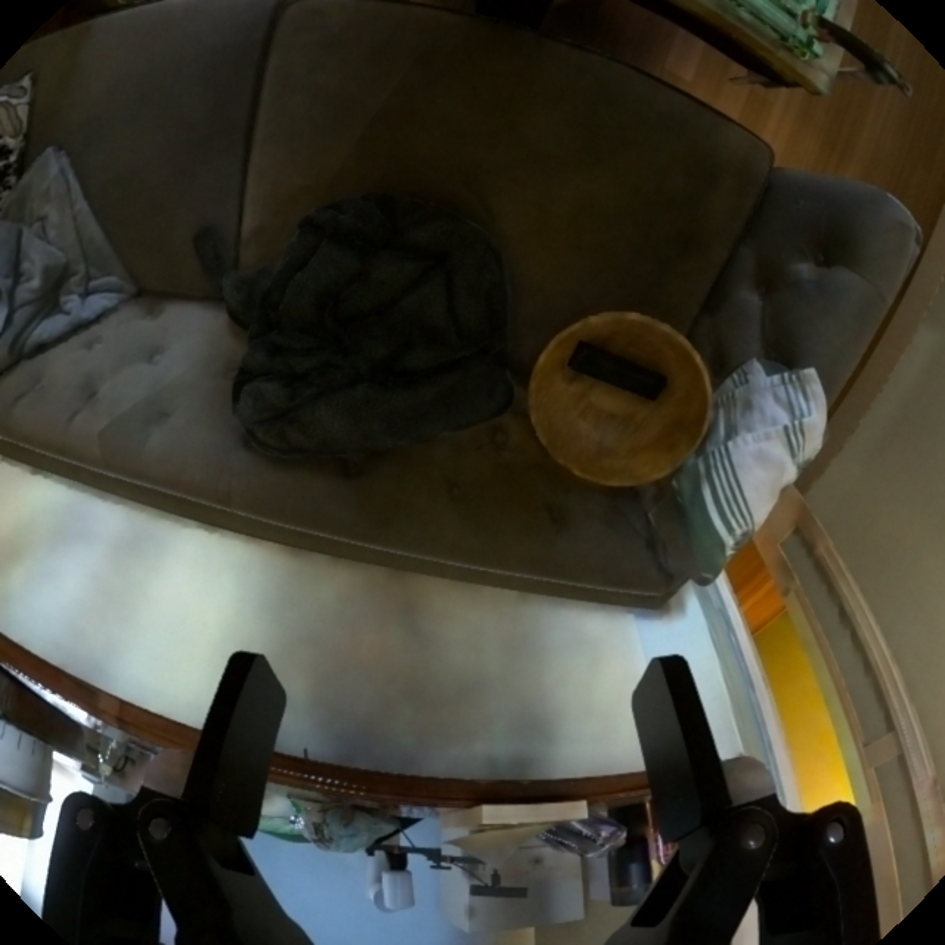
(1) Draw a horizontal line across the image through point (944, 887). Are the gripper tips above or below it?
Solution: Above
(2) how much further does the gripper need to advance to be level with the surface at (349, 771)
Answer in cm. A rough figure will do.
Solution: About 8 centimeters
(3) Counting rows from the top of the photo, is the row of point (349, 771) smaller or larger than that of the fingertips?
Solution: Larger
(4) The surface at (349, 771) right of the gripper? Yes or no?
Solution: No
